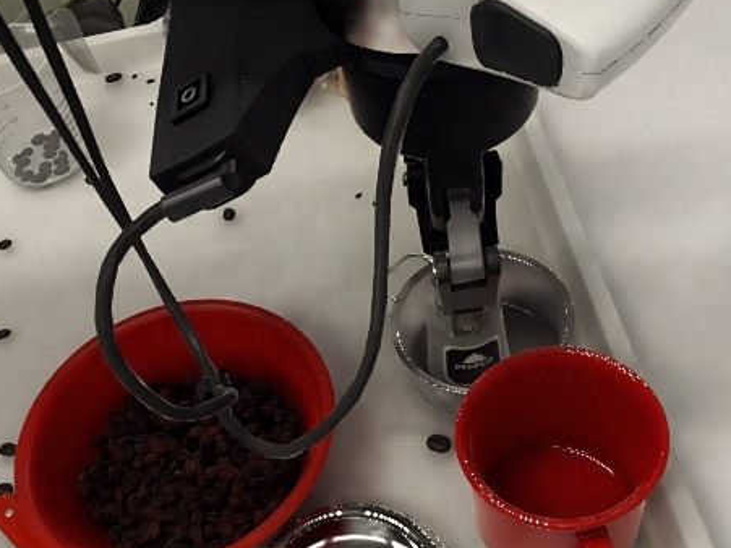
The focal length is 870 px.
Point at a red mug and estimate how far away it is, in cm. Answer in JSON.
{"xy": [590, 417], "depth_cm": 43.0}
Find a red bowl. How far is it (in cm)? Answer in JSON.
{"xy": [89, 394], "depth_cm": 47.7}
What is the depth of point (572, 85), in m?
0.256
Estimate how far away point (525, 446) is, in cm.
46.0
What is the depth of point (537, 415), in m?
0.438
